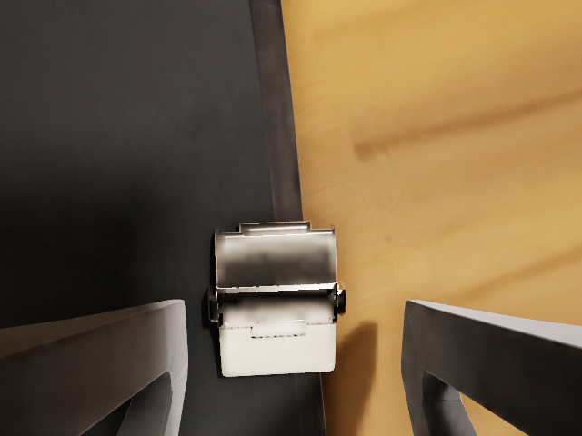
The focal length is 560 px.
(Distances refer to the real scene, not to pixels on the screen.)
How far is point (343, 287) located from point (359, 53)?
4.2cm

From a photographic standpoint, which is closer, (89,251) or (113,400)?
(113,400)

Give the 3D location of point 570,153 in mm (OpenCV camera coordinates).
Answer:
(53, -12, 107)

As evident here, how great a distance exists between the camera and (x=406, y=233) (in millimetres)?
109

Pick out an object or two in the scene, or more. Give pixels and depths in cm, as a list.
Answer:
- small silver watch component (286, 297): 10.1 cm

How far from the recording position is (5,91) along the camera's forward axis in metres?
0.09

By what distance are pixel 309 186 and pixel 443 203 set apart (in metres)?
0.03

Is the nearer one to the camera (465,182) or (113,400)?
(113,400)

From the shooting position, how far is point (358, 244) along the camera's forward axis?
0.358ft

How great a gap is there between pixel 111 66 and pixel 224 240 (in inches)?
1.38

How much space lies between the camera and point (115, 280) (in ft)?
0.34

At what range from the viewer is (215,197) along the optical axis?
4.00 inches

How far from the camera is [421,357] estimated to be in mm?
87

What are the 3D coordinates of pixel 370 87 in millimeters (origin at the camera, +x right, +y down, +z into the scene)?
(14, -23, 101)

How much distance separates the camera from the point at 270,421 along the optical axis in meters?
0.12

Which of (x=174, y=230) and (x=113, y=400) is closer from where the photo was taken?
(x=113, y=400)

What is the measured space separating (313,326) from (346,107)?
0.04 meters

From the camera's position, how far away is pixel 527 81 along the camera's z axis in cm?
10.2
